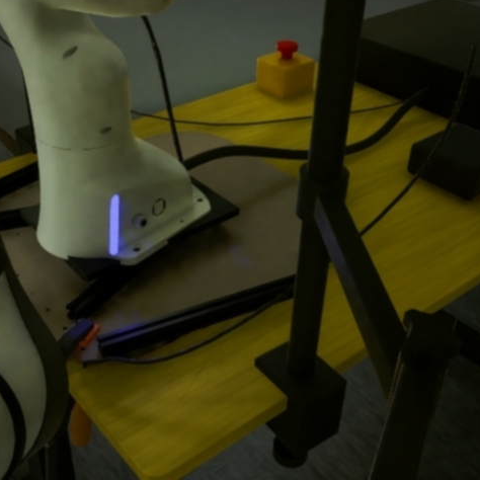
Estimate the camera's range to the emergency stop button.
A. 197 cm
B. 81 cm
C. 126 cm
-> C
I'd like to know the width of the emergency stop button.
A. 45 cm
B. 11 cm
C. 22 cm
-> B
